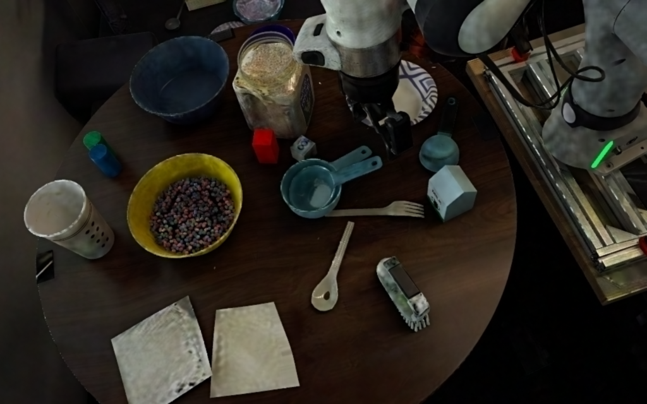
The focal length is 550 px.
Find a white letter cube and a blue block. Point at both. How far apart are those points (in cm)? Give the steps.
White letter cube: pixel (304, 151), depth ≈ 87.7 cm
Blue block: pixel (101, 151), depth ≈ 88.7 cm
Gap across the image ≈ 32.8 cm
Depth gap = 88.7 − 87.7 = 1.0 cm
Distance = √(gap across the image² + depth gap²) = √(32.8² + 1.0²) = 32.8 cm
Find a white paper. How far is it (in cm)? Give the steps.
Position in the image: (168, 356)
Opposite edges: (119, 369), (203, 341)
Size in the image = √((203 − 119)² + (369 − 341)²) = 89 px
Actual size ≈ 12.7 cm
Distance = focal length × actual size / size in the image = 550 × 12.7 / 89 = 78.5 cm
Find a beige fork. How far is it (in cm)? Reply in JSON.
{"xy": [397, 205], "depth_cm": 83.5}
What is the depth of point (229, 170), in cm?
84.0
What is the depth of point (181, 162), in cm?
86.5
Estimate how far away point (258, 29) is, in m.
1.037
